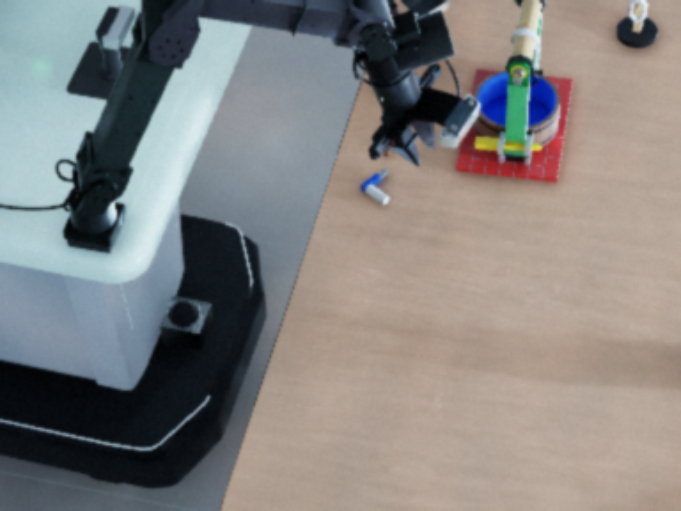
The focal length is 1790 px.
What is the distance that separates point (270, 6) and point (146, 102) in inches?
8.17

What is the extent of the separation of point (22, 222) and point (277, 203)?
1058mm

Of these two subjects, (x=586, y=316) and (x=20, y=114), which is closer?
(x=586, y=316)

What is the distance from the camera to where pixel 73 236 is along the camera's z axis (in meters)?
2.410

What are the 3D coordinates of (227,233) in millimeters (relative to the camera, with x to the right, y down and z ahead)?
(-205, -40, 3246)

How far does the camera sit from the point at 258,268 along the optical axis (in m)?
3.226

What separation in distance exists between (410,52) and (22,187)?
0.611 meters

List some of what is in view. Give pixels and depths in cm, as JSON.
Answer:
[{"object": "green post", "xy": [515, 119], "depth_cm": 241.7}]

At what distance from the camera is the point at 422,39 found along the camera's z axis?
2255 mm

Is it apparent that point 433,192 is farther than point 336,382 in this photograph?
Yes

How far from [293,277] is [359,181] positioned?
2.899ft

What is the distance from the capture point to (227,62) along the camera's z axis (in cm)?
267.5

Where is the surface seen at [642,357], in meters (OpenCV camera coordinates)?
(0.383, 0.129, 2.273)

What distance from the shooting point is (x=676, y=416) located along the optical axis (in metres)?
2.214

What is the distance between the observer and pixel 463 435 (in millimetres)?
2208

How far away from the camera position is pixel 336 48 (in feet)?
12.262

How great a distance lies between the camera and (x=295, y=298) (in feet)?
7.731

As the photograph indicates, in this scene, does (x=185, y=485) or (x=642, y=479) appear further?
(x=185, y=485)
